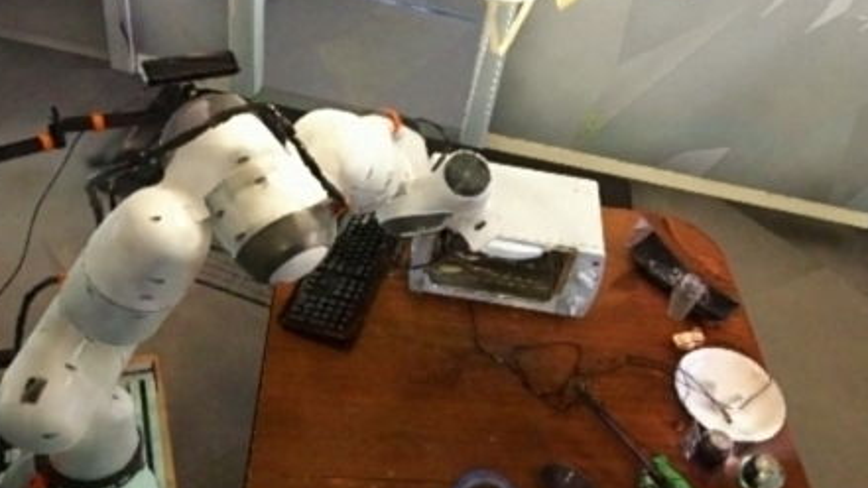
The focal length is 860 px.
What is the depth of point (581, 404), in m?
1.55
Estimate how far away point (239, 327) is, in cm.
257.4
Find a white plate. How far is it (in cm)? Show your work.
Position in the image: (733, 372)
Opposite edges: (688, 354), (771, 436)
Apparent size = √((771 − 688)² + (436 − 354)²) = 117 px
Actual size ≈ 22.2 cm
Distance from the camera = focal length × actual size / apparent size = 860 × 22.2 / 117 = 163.2 cm
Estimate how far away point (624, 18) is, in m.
3.04
